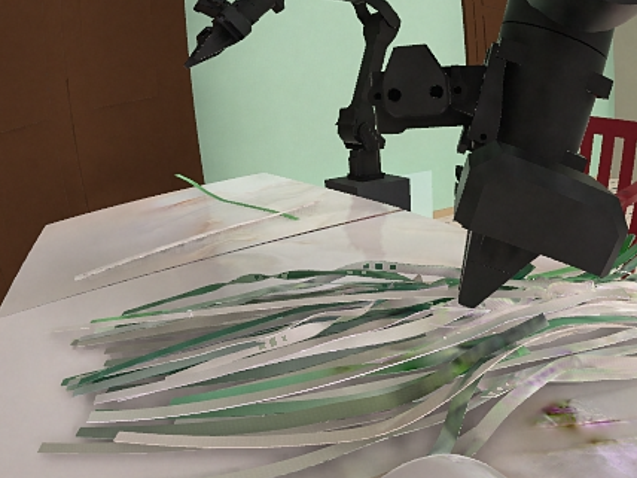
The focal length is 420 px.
### How far back from the lens is the spot at pixel column 267, row 411?
22.7 centimetres or so.

### Tell me: the green strip at column 244, row 279 or the white strip at column 221, row 311, which is nearer the camera?
It's the white strip.

### Which of the spot at pixel column 551, row 27 or the spot at pixel column 356, row 271 is the shorter distance from the camera?
It's the spot at pixel column 551, row 27.

### Measure the white strip at column 221, row 311 to the spot at pixel column 194, row 447, straight line.
It comes to 9.9 centimetres.

